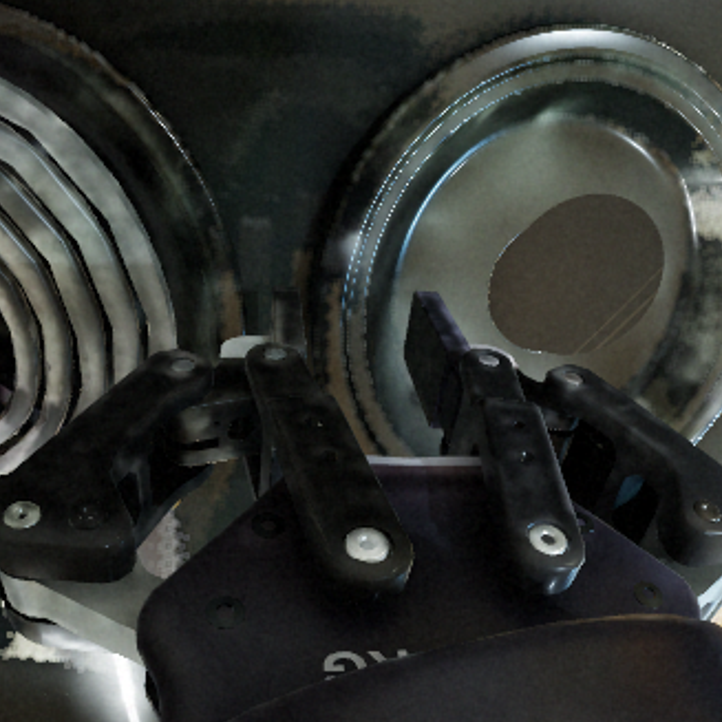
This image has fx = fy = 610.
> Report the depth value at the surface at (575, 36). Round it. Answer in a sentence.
The surface at (575, 36) sits 0.15 meters from the camera.
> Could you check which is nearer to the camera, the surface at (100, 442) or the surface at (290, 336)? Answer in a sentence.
Between the surface at (100, 442) and the surface at (290, 336), the one more in the foreground is the surface at (100, 442).
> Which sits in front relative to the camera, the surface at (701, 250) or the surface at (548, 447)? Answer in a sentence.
Between the surface at (701, 250) and the surface at (548, 447), the lens is nearest to the surface at (548, 447).
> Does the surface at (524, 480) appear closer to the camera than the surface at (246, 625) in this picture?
No
